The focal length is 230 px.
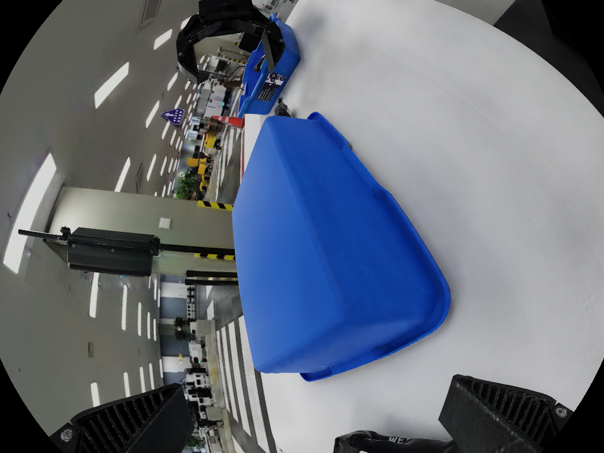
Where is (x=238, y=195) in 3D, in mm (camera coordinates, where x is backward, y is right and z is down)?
(-353, -103, -50)

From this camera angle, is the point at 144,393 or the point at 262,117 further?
the point at 262,117

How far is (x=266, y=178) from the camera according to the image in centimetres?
23.8

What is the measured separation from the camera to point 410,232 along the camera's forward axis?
0.537 ft

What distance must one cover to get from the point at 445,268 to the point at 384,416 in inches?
5.89

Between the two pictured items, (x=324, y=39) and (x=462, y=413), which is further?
(x=324, y=39)

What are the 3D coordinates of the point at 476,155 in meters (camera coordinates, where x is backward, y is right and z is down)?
(-0.119, 0.121, -0.049)

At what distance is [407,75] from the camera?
0.172 metres

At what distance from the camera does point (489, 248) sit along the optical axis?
0.358ft

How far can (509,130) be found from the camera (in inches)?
3.73

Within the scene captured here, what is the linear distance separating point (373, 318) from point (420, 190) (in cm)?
10.7

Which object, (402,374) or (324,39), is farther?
(324,39)

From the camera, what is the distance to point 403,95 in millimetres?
178

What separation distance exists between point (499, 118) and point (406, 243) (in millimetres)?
119

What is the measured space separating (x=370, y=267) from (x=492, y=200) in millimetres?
94

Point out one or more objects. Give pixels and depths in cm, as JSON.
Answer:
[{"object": "blue bin", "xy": [300, 259], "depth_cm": 15.6}]

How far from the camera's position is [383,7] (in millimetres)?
190

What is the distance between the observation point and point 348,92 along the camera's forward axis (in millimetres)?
254
